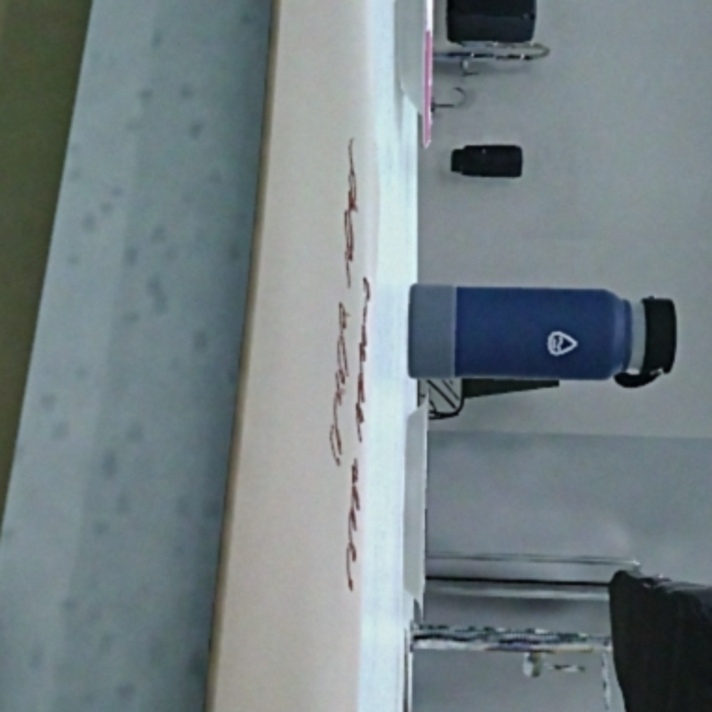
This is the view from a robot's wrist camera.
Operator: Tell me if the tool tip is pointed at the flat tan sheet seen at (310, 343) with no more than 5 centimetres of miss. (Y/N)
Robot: Y
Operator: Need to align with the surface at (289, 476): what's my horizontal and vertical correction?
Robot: Left 0.1 centimetres, then up 0.9 centimetres
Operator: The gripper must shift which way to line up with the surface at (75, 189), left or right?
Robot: Left
